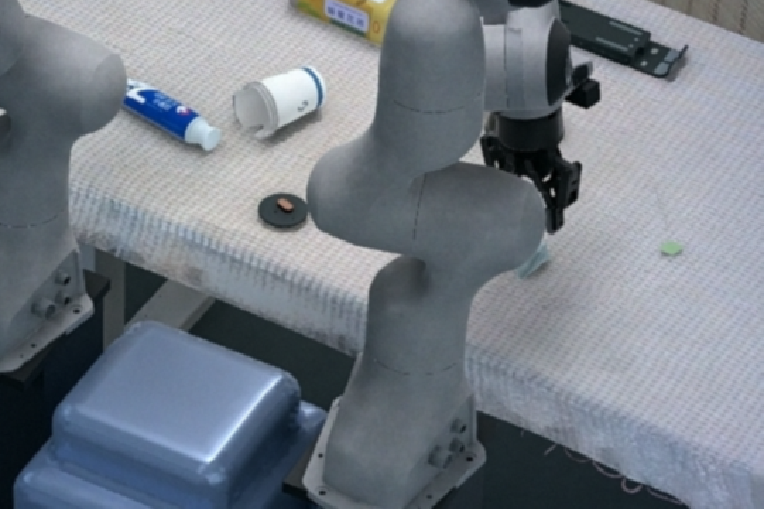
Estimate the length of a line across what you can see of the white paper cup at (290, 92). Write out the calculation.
Real size ≈ 5.8 cm
Opposite edges: (281, 73), (302, 115)
Size in pixels = √((302 − 281)² + (115 − 73)²) = 47 px
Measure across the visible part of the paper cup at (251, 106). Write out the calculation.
Real size ≈ 6.5 cm
Opposite edges: (245, 87), (262, 138)
Size in pixels = √((262 − 245)² + (138 − 87)²) = 54 px
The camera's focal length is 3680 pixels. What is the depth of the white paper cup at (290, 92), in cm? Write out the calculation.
Distance = focal length × real size ÷ size in pixels = 3680 × 5.8 ÷ 47 = 454.1 cm
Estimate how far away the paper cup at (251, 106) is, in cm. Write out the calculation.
Distance = focal length × real size ÷ size in pixels = 3680 × 6.5 ÷ 54 = 443.0 cm
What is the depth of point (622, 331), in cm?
428.4
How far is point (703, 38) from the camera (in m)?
4.714
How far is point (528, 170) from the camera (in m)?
4.259
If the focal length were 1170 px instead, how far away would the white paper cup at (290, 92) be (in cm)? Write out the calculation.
Distance = focal length × real size ÷ size in pixels = 1170 × 5.8 ÷ 47 = 144.4 cm
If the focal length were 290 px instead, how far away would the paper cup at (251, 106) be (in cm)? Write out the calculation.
Distance = focal length × real size ÷ size in pixels = 290 × 6.5 ÷ 54 = 34.9 cm
